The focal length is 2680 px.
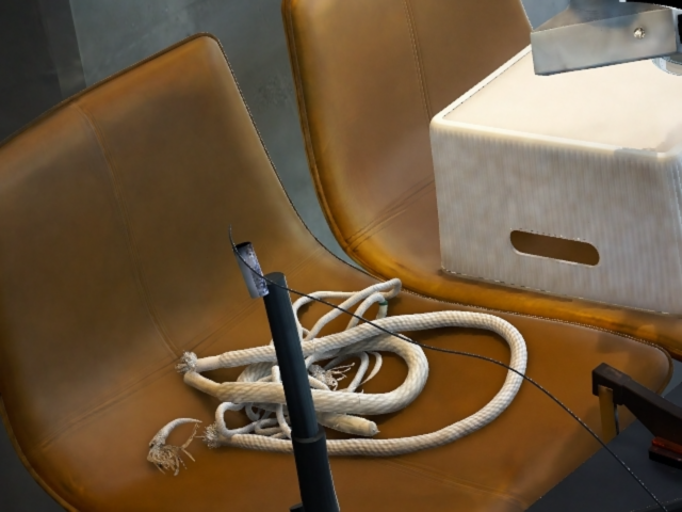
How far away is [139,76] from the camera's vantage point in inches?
96.85

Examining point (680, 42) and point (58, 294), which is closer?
point (680, 42)

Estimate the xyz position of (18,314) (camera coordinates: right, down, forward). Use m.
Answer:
(-0.282, 0.051, 2.347)

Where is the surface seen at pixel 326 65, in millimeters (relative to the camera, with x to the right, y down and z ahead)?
(-14, -183, 2587)

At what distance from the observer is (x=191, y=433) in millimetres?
2436

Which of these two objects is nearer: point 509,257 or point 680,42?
point 680,42

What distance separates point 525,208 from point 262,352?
10.95 inches

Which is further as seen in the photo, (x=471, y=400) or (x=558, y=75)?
(x=558, y=75)

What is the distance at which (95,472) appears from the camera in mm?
2358

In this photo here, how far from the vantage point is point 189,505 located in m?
2.310

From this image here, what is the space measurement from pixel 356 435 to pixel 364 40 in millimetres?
445

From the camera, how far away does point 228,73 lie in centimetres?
252.1

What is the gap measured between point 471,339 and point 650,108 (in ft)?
0.888

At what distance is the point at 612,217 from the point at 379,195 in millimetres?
307

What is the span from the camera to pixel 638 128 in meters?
2.446

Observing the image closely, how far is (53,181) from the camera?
2.377 metres

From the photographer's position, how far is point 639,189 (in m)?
2.405
